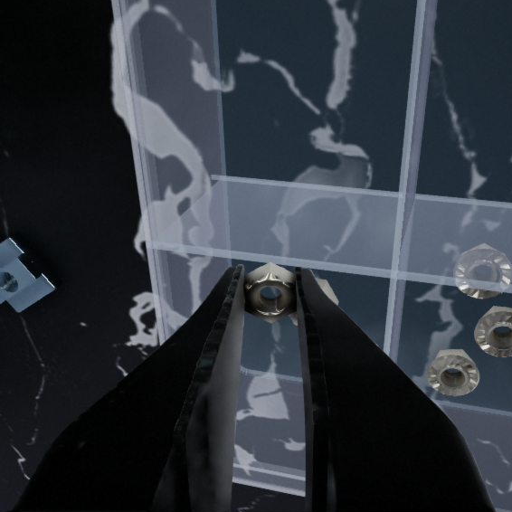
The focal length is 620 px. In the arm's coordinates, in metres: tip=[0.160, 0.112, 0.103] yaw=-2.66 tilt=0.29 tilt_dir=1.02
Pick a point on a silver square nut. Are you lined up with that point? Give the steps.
Silver square nut: at (20, 289)
Going straight down, the gripper lands at: (287, 287)
Error right in the picture ≈ -0.081 m
Error up in the picture ≈ -0.010 m
Picture right, in the arm's axes = (cos(yaw), sin(yaw)) = (cos(-2.66), sin(-2.66)) = (-0.886, -0.463)
Picture up, in the arm's axes = (-sin(yaw), cos(yaw)) = (0.463, -0.886)
Move = error right · picture right + error up · picture up = -0.081 · (-0.886, -0.463) + (-0.010) · (0.463, -0.886) = (0.067, 0.046) m
New position = tip + move = (0.160, 0.112) + (0.067, 0.046) = (0.227, 0.158) m
Distance to move = √(0.067² + 0.046²) = 0.081 m
Lined up (within 0.02 m)? 0.081 ≥ 0.02, so no
